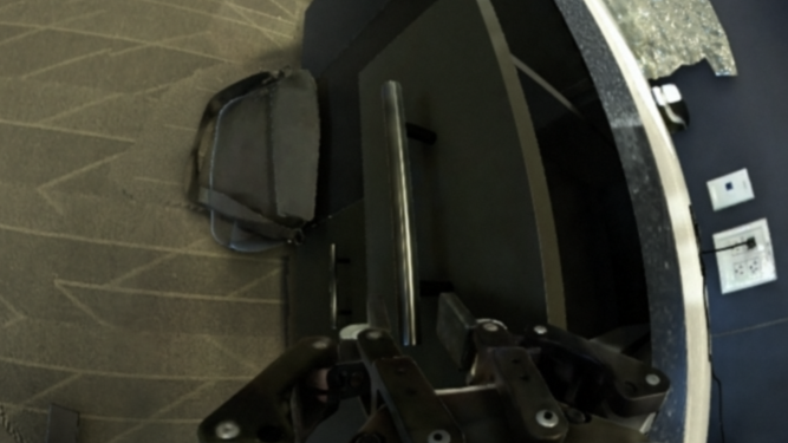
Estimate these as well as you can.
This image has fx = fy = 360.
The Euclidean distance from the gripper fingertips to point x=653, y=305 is 234 millimetres.
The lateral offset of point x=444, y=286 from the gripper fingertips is 24 millimetres right.
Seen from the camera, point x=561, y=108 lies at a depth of 316 millimetres.
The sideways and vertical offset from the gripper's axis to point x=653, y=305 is 227 millimetres right and 37 millimetres down.
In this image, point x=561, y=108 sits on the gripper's right.
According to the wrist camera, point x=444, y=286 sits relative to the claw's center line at 4 millimetres up.
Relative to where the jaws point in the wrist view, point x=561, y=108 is 130 millimetres up.
